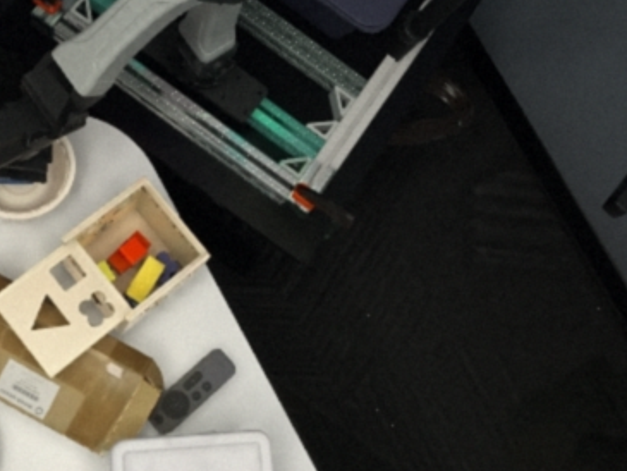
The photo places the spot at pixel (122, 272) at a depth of 130 centimetres.
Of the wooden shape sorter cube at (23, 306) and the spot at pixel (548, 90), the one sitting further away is the spot at pixel (548, 90).
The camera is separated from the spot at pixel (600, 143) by 215 centimetres.
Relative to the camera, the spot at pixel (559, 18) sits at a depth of 207 centimetres.
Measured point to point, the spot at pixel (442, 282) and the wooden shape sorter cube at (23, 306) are 130 centimetres apart.
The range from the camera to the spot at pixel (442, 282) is 227 centimetres.
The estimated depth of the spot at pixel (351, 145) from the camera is 143 centimetres.
